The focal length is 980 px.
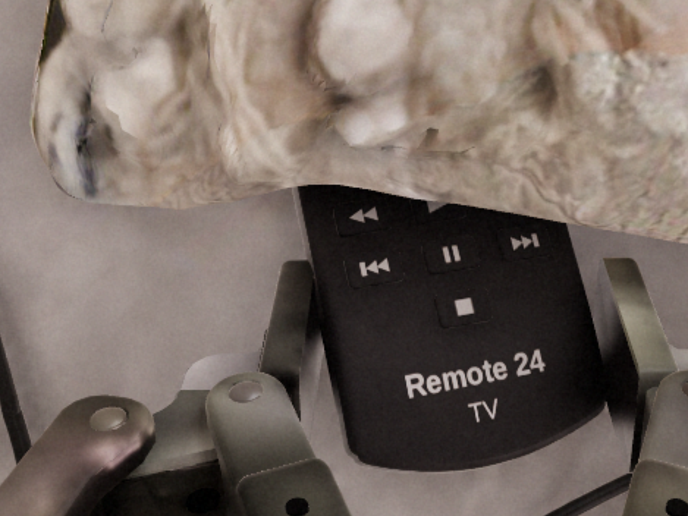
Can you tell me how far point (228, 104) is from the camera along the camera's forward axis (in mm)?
151

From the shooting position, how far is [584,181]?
155 mm

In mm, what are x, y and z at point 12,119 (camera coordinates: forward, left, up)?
(229, 75, 32)

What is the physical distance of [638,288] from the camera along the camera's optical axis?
16.9cm

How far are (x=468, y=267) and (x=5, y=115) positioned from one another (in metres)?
0.12

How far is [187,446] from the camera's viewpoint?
143mm

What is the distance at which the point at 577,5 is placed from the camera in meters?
0.14

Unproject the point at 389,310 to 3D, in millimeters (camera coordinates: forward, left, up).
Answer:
(175, -8, -9)

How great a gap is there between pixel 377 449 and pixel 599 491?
5.9cm

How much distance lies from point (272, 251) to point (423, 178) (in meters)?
0.09

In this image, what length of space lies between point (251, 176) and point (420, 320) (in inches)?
1.65

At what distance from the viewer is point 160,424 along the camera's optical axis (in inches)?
5.81

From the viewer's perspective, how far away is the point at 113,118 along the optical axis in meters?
0.15

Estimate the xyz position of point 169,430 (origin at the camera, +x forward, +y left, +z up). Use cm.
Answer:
(14.6, 2.5, -2.5)

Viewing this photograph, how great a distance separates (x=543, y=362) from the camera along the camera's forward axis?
0.577 ft

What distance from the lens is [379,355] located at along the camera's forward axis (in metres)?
0.17
